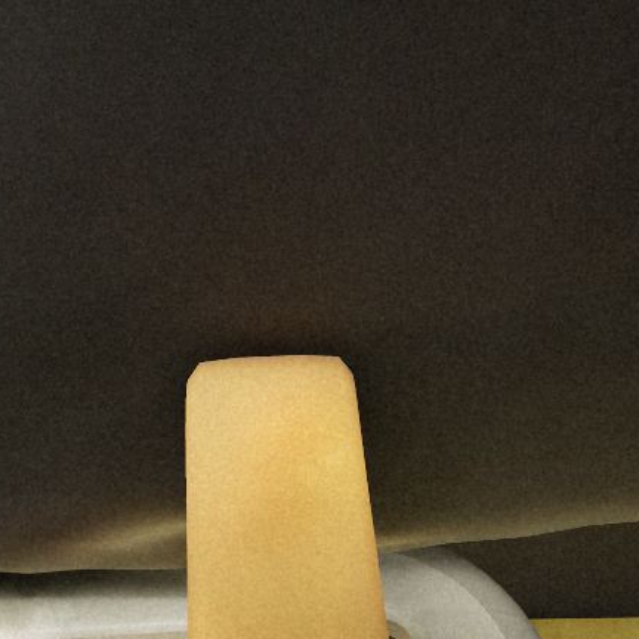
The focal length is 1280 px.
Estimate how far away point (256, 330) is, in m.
0.13
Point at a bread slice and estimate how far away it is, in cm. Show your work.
Location: (299, 431)
Edge pixels: (186, 499), (369, 496)
Span in the image = √((369 - 186)² + (499 - 496)²) = 183 px
Real span ≈ 1.7 cm
Distance from the camera = focal length × real span / span in the image = 1280 × 1.7 / 183 = 11.9 cm
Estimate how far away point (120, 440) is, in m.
0.15
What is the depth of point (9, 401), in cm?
14.6
